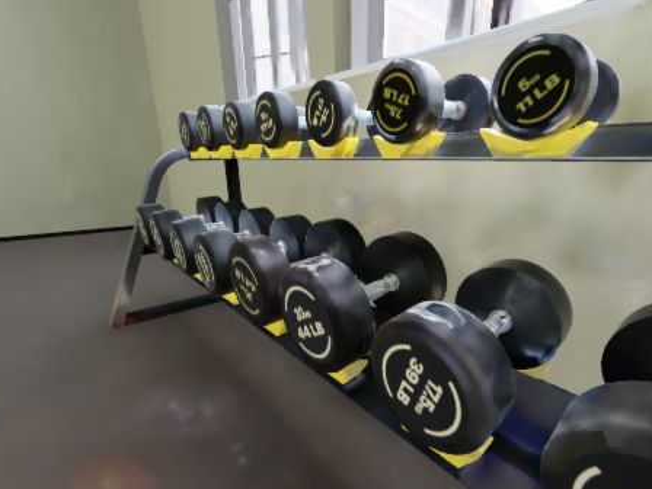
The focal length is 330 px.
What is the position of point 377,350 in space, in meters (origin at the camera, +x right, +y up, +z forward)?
(0.070, -0.140, 0.416)

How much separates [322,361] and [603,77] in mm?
646

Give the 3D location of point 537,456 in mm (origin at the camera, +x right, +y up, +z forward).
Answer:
(249, -251, 334)

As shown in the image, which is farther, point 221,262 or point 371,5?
point 371,5

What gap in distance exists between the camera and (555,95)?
38.3 cm

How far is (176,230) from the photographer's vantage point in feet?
3.444

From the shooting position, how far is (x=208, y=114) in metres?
1.251

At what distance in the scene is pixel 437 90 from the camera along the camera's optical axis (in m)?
0.541

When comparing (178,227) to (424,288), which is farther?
(178,227)

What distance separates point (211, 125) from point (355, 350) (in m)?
1.037

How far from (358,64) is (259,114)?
2.286ft

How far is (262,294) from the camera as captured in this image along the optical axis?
0.671 metres

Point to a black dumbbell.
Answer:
(277, 136)

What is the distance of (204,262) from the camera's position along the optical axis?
2.956 ft

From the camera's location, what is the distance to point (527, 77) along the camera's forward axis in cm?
40.5

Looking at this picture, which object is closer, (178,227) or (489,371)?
(489,371)

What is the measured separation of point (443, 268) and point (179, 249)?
0.803 meters

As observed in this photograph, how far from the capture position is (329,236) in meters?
0.819
